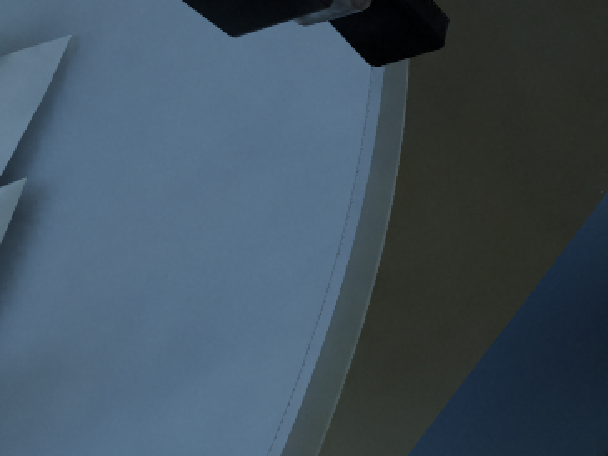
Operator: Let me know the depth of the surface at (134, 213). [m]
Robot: Roughly 1.24 m
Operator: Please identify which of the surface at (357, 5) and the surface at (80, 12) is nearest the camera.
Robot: The surface at (357, 5)
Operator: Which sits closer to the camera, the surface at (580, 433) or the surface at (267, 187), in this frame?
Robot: The surface at (580, 433)
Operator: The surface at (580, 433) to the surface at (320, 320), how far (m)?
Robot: Roughly 0.73 m
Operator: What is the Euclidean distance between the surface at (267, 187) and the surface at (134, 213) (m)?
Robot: Roughly 0.04 m
